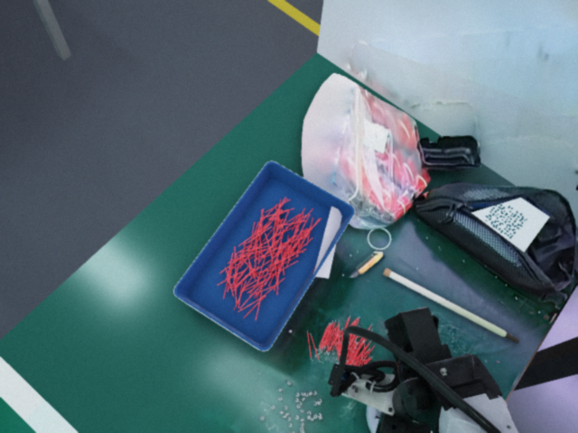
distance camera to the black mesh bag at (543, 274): 34.9 in
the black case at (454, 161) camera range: 38.5 in
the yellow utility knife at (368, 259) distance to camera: 36.6 in
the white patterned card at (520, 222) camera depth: 35.5 in
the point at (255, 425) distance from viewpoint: 32.2 in
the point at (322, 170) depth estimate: 38.0 in
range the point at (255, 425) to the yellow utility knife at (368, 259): 12.7 in
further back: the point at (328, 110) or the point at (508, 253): the point at (328, 110)
